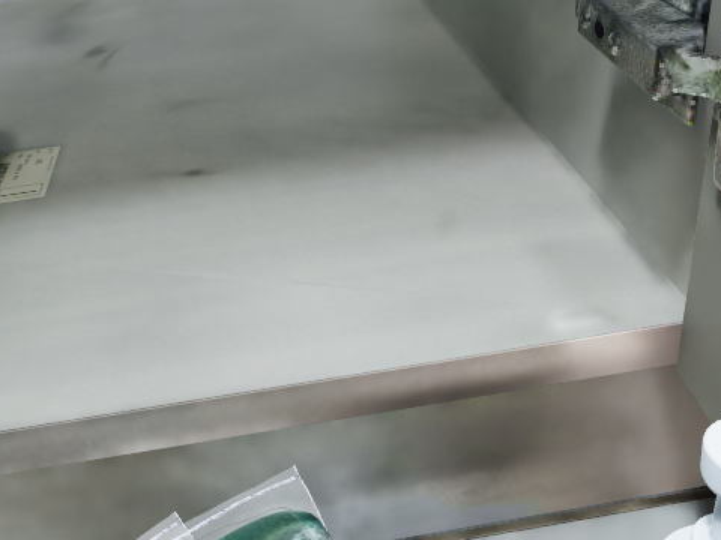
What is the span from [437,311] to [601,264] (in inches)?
2.63

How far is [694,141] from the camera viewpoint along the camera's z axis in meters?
0.296

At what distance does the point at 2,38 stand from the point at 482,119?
0.389 meters

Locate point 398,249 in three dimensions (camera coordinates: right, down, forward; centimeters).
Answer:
(1.5, -0.8, 36.1)

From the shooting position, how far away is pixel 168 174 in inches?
17.14

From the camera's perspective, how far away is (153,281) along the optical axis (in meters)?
0.354

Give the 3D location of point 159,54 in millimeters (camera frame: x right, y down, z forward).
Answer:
(-132, -142, 591)

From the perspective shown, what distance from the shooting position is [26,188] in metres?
0.435

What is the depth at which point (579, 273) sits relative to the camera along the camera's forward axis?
33.7cm

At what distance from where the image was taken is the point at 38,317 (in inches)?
13.33

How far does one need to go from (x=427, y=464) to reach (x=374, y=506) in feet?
0.096

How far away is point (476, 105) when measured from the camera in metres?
0.477

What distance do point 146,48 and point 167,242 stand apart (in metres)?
0.271

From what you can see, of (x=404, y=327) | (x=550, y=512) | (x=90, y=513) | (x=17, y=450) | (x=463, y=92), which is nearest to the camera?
(x=17, y=450)

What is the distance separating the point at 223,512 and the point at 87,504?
2.87 inches

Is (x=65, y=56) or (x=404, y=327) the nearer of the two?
(x=404, y=327)

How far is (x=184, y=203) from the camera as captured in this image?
40.9 cm

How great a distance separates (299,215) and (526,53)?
148 millimetres

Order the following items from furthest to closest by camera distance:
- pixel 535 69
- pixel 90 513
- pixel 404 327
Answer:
pixel 535 69 → pixel 90 513 → pixel 404 327

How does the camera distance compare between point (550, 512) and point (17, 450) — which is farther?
point (550, 512)

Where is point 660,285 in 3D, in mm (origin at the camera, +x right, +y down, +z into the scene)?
(107, 6, 327)

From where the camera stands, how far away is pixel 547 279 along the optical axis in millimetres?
335

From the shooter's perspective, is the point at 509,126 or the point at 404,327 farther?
the point at 509,126
